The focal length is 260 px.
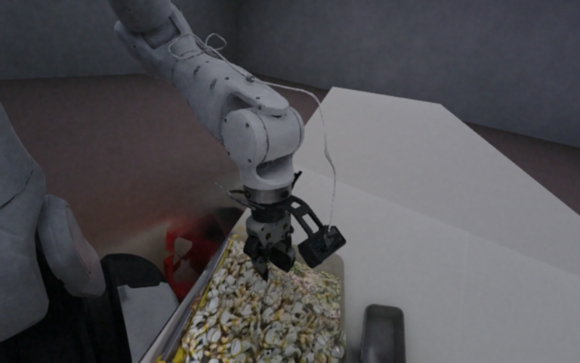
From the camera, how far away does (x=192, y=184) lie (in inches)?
82.15

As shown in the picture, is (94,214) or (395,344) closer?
(395,344)

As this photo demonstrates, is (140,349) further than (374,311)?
Yes

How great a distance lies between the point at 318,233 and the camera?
382 millimetres

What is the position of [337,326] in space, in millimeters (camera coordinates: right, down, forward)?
(75, 228, 413)

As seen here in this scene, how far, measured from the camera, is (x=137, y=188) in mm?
1948

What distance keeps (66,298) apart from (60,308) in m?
0.028

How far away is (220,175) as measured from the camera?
7.428 ft

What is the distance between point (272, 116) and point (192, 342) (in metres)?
0.325

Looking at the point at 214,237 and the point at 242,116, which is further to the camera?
the point at 214,237

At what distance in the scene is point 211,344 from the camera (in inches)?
14.17

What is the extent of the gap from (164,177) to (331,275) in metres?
1.974

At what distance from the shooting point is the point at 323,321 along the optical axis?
16.13 inches

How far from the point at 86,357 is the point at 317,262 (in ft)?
2.344

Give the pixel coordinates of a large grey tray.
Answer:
[169,351]

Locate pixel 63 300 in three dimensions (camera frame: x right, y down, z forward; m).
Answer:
(-0.548, 0.287, 0.631)

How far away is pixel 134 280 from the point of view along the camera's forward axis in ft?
2.813

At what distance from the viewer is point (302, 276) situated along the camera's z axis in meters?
0.482
